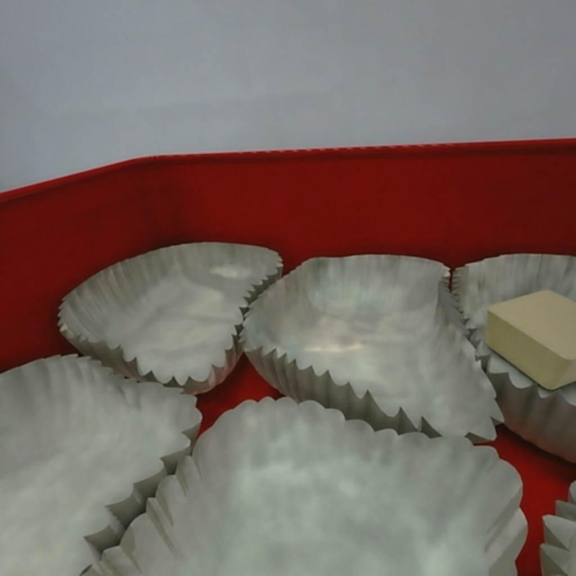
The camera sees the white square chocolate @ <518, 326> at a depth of ten centimetres.
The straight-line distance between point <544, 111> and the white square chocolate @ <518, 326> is sixteen centimetres.
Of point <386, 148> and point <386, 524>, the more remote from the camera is point <386, 148>.
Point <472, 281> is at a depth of twelve centimetres.
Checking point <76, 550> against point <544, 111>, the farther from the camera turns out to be point <544, 111>.
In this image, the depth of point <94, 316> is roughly twelve centimetres.
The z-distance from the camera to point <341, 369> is eleven centimetres.
